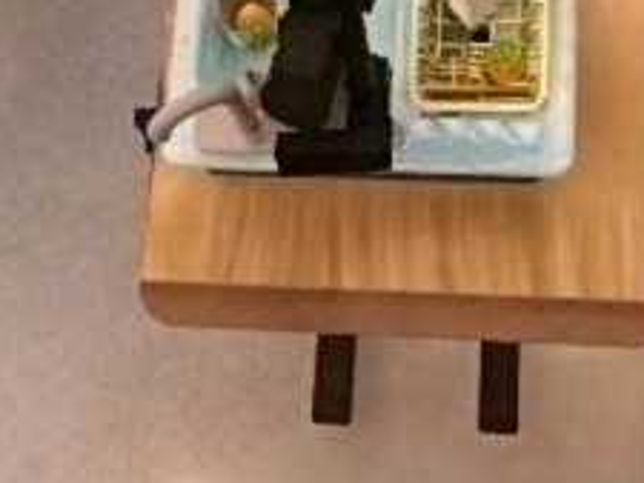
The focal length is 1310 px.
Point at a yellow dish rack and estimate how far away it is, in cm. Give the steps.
Position in the image: (447, 98)
Opposite edges: (412, 22), (548, 22)
Size in pixels = 548 - 412 = 136 px
Actual size ~ 13.2 cm
Depth = focal length * actual size / size in pixels = 1310 * 13.2 / 136 = 127.1 cm
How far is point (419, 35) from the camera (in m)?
1.269
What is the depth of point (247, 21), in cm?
132.0
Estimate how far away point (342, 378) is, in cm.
189.1
